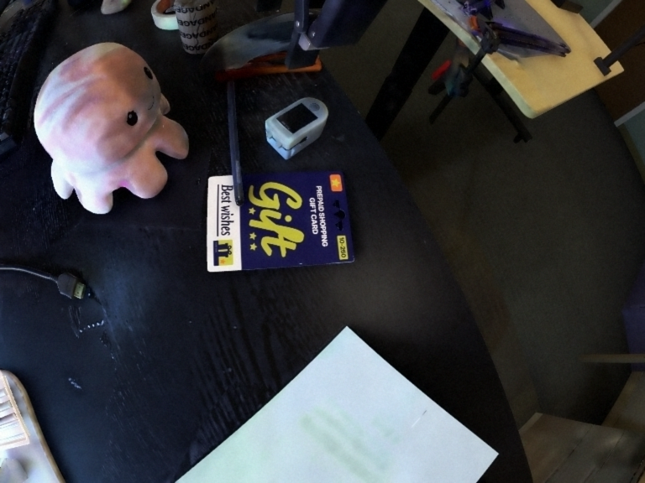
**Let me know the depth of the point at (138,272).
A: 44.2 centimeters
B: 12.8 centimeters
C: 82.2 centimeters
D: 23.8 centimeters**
D

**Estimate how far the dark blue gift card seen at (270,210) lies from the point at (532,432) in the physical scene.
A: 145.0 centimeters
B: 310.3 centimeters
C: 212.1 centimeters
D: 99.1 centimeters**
A

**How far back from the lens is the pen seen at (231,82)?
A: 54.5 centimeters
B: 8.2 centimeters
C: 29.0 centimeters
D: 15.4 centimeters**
C

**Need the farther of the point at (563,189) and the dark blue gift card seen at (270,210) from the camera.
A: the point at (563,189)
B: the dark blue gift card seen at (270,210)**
A

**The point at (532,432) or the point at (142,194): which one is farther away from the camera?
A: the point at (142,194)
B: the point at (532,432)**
B

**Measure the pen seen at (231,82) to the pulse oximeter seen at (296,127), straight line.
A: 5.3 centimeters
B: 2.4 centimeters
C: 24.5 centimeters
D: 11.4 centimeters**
D

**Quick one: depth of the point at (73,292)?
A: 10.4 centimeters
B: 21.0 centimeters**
B

